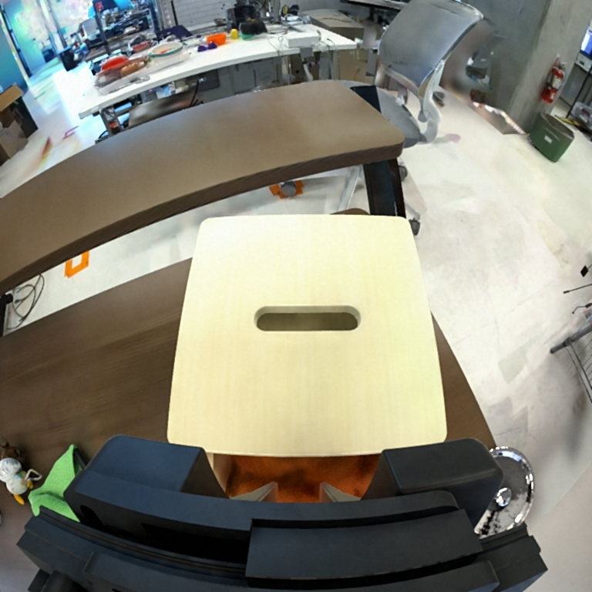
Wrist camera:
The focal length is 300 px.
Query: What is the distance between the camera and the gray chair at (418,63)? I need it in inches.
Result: approx. 31.1 inches
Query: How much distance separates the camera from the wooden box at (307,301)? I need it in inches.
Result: approx. 6.8 inches
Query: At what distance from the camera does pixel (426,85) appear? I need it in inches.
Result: approx. 25.1 inches
